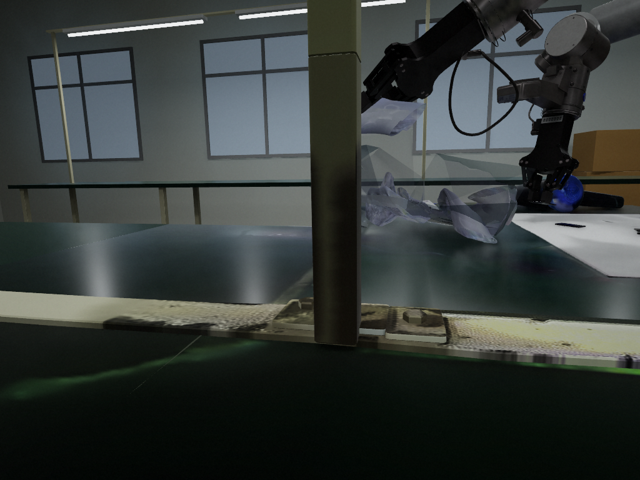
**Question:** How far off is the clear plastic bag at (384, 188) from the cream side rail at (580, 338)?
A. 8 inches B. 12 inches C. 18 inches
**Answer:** B.

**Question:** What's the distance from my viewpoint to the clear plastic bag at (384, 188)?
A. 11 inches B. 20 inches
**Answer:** B.

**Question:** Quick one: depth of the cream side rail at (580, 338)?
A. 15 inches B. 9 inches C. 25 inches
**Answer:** B.

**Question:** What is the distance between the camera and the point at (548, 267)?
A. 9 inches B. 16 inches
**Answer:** B.

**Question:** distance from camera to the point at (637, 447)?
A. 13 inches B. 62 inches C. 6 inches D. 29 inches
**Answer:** C.

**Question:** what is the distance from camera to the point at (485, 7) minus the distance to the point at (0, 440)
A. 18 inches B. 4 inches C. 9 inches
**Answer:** C.

